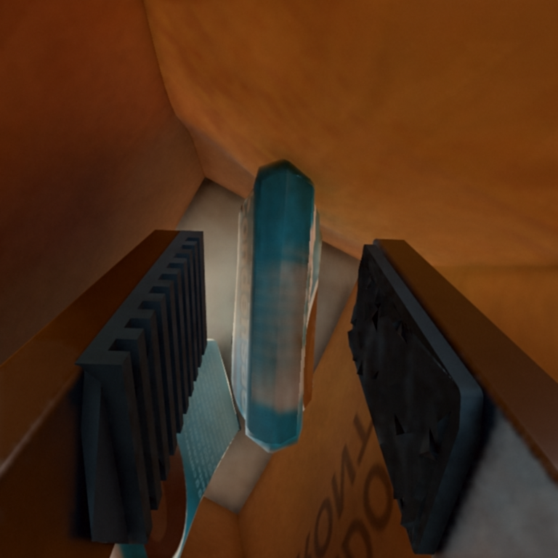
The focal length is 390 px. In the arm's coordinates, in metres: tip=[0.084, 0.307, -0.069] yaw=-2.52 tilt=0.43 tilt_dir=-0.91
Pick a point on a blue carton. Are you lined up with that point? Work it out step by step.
Blue carton: pixel (289, 206)
Where the gripper would land: (277, 291)
Gap right in the picture ≈ 0.002 m
Gap up in the picture ≈ 0.022 m
Picture right, in the arm's axes = (cos(yaw), sin(yaw)) = (cos(-2.52), sin(-2.52)) = (-0.813, -0.582)
Picture up, in the arm's axes = (-sin(yaw), cos(yaw)) = (0.582, -0.813)
Move = gap right × picture right + gap up × picture up = 0.002 × (-0.813, -0.582) + 0.022 × (0.582, -0.813) = (0.011, -0.019) m
New position = tip + move = (0.084, 0.307) + (0.011, -0.019) = (0.095, 0.288) m
Distance to move = √(0.011² + (-0.019)²) = 0.022 m
Lined up (within 0.02 m)? 0.022 ≥ 0.02, so no
